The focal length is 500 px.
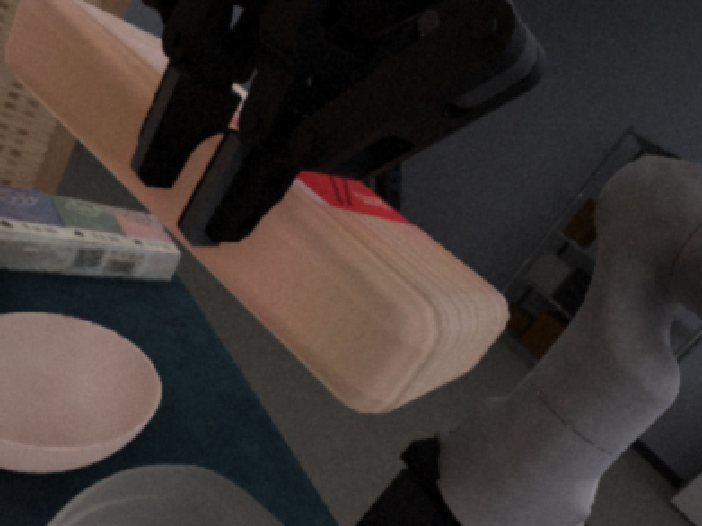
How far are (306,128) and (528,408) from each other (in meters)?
0.401

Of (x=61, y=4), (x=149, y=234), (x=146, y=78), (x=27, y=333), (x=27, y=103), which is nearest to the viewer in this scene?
(x=146, y=78)

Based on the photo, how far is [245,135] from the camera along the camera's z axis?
0.442 ft

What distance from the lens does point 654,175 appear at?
42.2cm

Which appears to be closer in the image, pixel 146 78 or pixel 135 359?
pixel 146 78

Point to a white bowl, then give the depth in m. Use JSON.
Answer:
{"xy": [0, 408], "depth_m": 0.337}

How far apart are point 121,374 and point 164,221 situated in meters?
0.250

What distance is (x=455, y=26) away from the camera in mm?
100

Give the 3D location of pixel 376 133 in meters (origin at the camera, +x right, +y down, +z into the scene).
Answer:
(0.007, -0.028, 0.113)

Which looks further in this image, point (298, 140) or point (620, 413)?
point (620, 413)

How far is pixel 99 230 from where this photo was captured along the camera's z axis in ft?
1.673

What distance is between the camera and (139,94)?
184 mm

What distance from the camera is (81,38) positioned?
7.92 inches

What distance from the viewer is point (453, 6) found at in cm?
10.8

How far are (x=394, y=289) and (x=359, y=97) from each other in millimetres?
50

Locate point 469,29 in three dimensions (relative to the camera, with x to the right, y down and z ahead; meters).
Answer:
(0.024, -0.044, 0.096)

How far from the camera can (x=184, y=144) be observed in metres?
0.166

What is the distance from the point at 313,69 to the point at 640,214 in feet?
1.282
